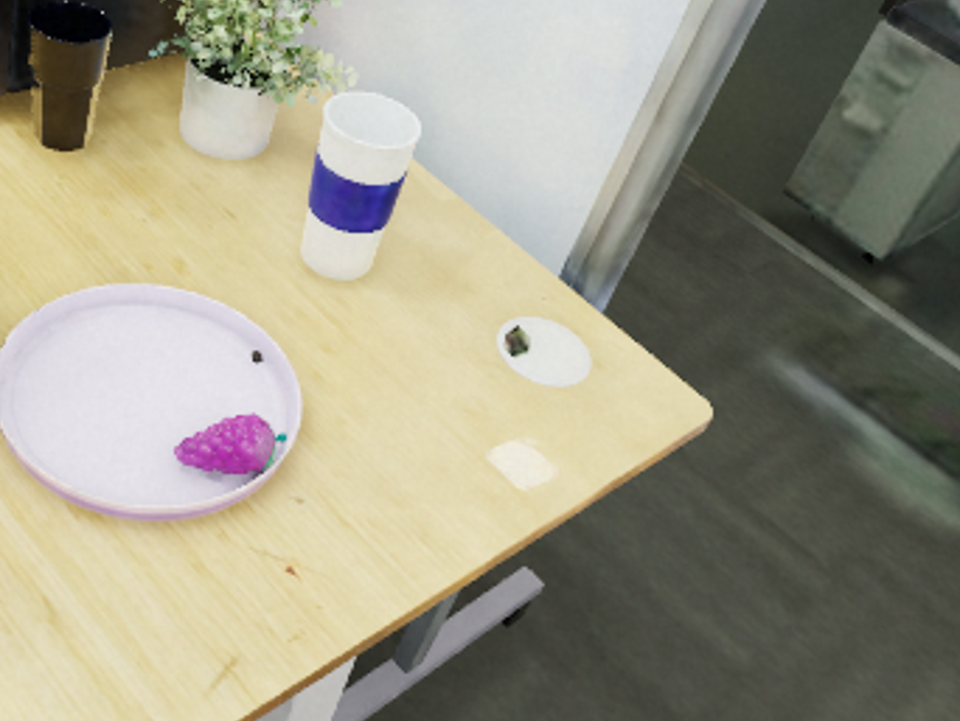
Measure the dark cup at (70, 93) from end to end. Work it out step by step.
Actual span ≈ 14.3 cm
Opposite edges: (70, 0), (70, 150)
Span in pixels = 150 - 0 = 150 px
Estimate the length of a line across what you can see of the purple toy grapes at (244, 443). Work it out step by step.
Actual span ≈ 8.6 cm
Opposite edges: (177, 457), (285, 436)
Span in pixels = sqrt((285 - 177)^2 + (457 - 436)^2) = 110 px
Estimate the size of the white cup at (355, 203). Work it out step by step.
Actual span ≈ 17.3 cm
Opposite edges: (342, 280), (376, 95)
Span in pixels = sqrt((376 - 342)^2 + (280 - 95)^2) = 188 px
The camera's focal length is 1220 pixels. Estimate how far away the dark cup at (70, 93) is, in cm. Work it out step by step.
Distance = focal length * actual span / span in pixels = 1220 * 14.3 / 150 = 116.3 cm
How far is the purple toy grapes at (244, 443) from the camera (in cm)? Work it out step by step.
Distance = focal length * actual span / span in pixels = 1220 * 8.6 / 110 = 95.4 cm
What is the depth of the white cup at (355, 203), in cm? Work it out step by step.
Distance = focal length * actual span / span in pixels = 1220 * 17.3 / 188 = 112.3 cm
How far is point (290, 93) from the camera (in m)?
1.16
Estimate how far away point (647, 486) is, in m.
2.23
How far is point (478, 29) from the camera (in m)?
1.28
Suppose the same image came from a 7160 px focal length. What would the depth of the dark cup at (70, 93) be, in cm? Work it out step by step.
Distance = focal length * actual span / span in pixels = 7160 * 14.3 / 150 = 682.6 cm
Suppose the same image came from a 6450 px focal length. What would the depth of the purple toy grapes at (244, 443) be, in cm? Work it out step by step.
Distance = focal length * actual span / span in pixels = 6450 * 8.6 / 110 = 504.3 cm
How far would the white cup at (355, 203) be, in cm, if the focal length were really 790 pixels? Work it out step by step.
Distance = focal length * actual span / span in pixels = 790 * 17.3 / 188 = 72.7 cm
